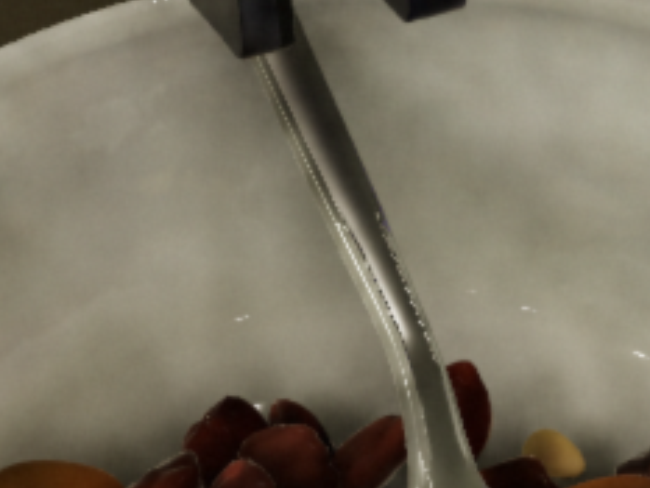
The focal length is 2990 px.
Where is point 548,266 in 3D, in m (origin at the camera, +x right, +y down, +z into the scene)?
(0.029, 0.003, 0.396)

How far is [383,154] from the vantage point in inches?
15.42

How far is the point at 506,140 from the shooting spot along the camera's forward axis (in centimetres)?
39.0

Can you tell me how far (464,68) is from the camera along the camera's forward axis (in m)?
0.385

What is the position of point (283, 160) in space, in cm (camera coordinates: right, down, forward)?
(-0.5, -1.1, 39.0)

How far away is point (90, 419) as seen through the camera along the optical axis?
0.387 m

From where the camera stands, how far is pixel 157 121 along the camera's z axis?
38.1 centimetres

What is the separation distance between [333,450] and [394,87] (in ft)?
0.155

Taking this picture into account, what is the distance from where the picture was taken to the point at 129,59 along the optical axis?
37.5 cm

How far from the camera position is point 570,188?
0.391m

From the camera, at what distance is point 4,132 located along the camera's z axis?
1.210ft

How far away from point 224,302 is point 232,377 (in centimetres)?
1.0

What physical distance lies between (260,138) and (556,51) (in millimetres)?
39

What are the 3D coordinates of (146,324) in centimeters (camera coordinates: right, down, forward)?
(-2.3, 1.1, 39.2)

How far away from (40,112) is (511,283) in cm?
6.9

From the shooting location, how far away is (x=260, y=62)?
37.1 cm

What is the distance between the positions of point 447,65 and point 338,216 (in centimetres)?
3.4
